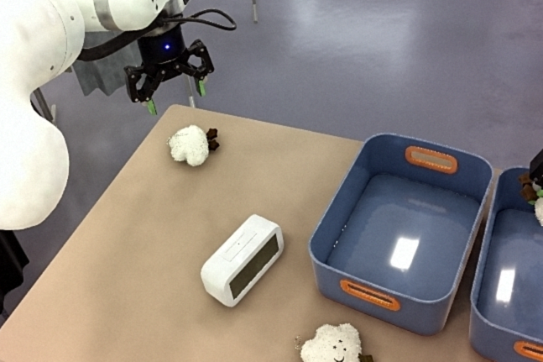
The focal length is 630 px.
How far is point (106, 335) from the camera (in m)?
0.93
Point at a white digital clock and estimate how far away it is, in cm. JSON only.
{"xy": [249, 247], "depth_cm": 92.1}
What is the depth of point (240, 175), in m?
1.13
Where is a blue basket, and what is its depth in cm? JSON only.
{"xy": [386, 206], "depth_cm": 101.0}
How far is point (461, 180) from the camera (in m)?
0.99
